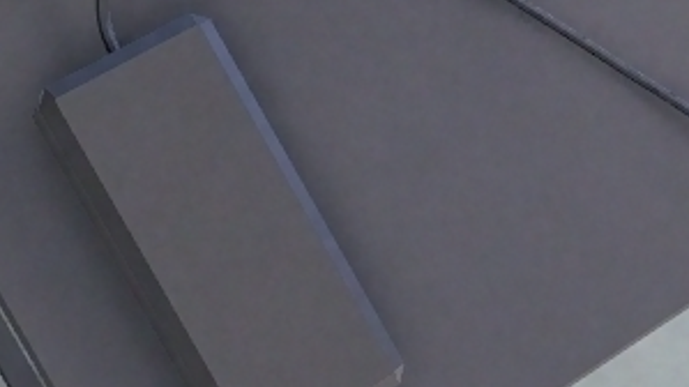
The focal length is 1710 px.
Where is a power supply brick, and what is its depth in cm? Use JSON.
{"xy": [217, 194], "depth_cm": 54.5}
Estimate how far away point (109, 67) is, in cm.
54.0
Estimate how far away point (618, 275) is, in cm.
62.5
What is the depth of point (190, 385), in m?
0.56
